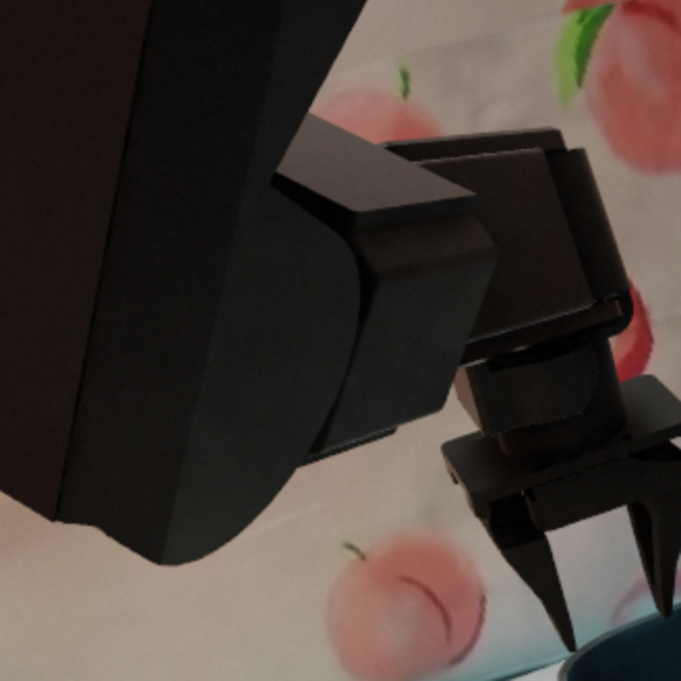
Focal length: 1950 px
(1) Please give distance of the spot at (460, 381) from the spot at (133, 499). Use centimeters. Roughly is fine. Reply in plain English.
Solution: About 33 cm, straight-line.
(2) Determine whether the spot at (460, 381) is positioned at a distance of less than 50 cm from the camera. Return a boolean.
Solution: False
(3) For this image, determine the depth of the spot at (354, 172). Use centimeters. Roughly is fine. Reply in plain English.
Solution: The depth is 60 cm.
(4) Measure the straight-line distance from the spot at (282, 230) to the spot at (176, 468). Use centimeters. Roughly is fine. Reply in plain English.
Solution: roughly 7 cm
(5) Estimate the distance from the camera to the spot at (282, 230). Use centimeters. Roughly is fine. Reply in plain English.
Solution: About 50 cm from the camera.
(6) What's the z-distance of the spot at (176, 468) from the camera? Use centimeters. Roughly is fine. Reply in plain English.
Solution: The spot at (176, 468) sits about 51 cm away.
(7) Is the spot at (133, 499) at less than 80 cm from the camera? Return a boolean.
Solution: True
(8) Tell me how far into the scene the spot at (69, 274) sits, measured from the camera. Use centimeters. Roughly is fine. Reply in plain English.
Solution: Its depth is about 48 cm.
